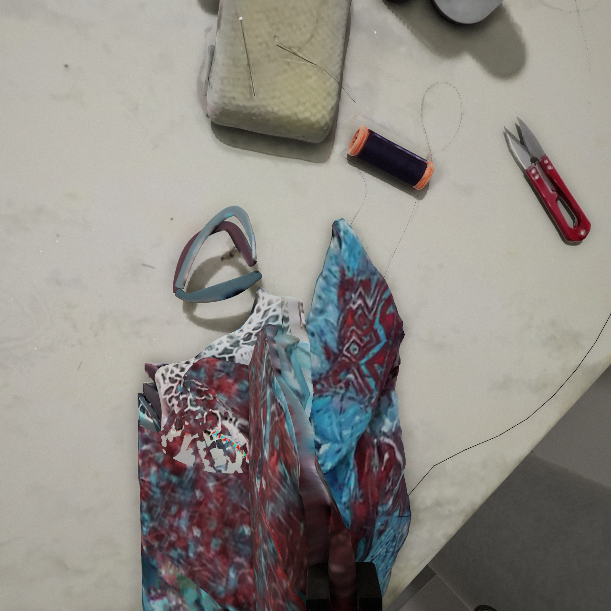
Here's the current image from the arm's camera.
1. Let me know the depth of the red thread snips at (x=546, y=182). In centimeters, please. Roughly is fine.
38 centimetres
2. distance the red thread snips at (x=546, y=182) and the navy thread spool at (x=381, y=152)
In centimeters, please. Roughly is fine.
14 centimetres
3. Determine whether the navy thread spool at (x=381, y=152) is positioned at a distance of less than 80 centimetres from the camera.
Yes
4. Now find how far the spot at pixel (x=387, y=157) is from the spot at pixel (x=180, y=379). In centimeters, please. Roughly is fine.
19 centimetres
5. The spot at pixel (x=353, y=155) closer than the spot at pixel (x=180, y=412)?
No
